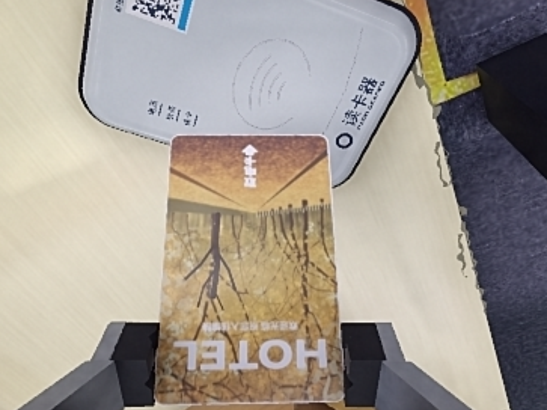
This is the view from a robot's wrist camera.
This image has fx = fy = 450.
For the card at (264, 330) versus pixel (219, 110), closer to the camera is the card at (264, 330).
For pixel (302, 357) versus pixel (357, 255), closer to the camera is pixel (302, 357).
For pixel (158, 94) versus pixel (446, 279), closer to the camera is pixel (158, 94).
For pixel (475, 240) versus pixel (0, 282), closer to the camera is pixel (0, 282).
